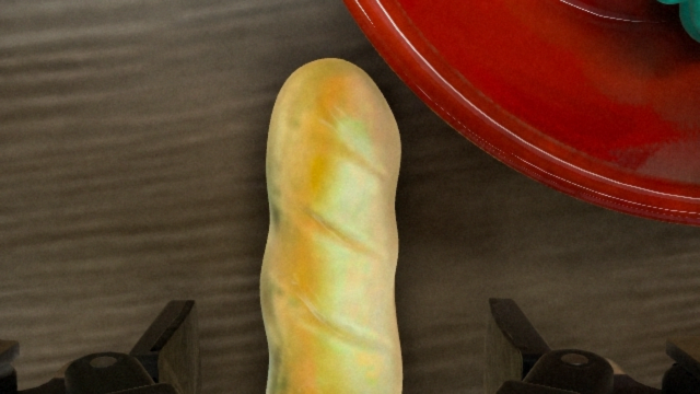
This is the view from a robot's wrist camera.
Find the depth of the yellow bread roll located at 313,303. A rough figure will do.
Along the camera's viewing axis, the yellow bread roll located at 313,303 is 16 cm out.
Find the depth of the point at 532,67. A rough figure will do.
Along the camera's viewing axis, the point at 532,67 is 16 cm out.
Find the depth of the point at 41,357. A rough figure will do.
Along the camera's viewing axis, the point at 41,357 is 19 cm out.
